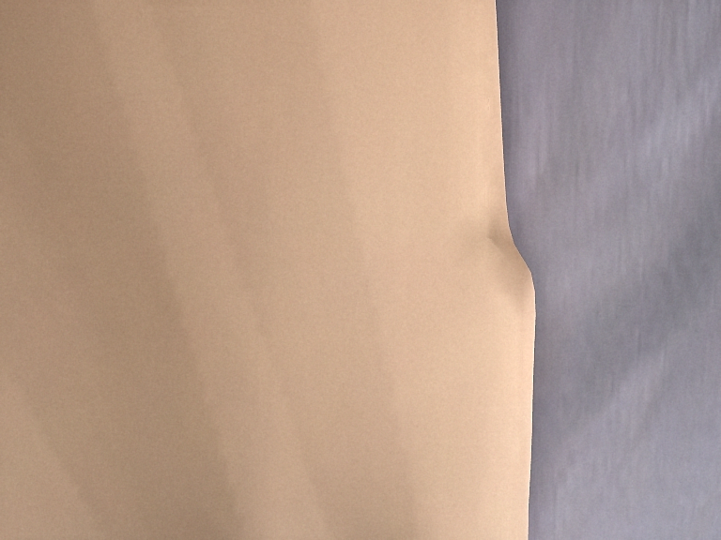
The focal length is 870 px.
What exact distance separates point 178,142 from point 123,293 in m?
0.016

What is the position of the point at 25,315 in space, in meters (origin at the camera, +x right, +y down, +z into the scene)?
(-0.033, 0.005, 0.086)

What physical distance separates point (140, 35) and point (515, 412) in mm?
58

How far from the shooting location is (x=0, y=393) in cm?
8.7

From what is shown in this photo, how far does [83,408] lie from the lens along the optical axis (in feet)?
0.291

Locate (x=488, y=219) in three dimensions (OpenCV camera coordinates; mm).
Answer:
(14, -6, 97)

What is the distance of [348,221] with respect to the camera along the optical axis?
9.2cm

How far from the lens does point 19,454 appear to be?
0.088 metres

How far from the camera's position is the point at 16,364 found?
0.087m

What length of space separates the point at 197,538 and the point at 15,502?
0.019m

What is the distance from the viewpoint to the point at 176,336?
90 mm

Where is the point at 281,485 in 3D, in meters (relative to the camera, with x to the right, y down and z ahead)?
(-0.009, 0.023, 0.094)

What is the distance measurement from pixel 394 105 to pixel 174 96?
0.90 inches

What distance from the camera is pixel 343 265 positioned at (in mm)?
93

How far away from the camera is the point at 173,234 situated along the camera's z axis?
0.089 m

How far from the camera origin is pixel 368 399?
95mm
